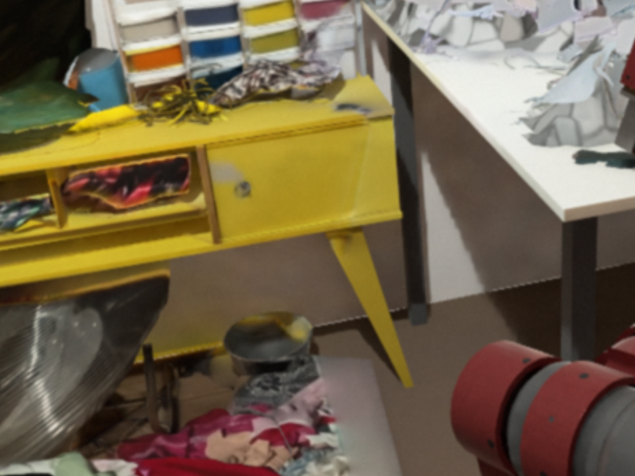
- I want the depth gap: how far behind the yellow cabinet at 324,163 is the dark bowl at 270,331? Use a full sentence.
- Subtracting the depth of the yellow cabinet at 324,163 from that of the dark bowl at 270,331 gives 0.45 m.
- Does the camera see the surface at 564,395 at a greater distance than the patterned cloth at 258,82?
- no
- What's the depth of the surface at 170,373 in this frame? Use a full sentence.
- The surface at 170,373 sits 2.31 m from the camera.
- For this image, determine the depth of the surface at 72,199. Use a full sentence.
- The surface at 72,199 is at a depth of 1.87 m.
- Say the depth of the surface at 48,361. Use a full sentence.
- The camera is separated from the surface at 48,361 by 1.99 m.
- How far does the camera sit from the surface at 98,120? Use a full sentence.
- The surface at 98,120 appears at a camera distance of 1.87 m.
- Check whether the distance from the camera to the surface at 100,312 is below 0.9 m.
- no
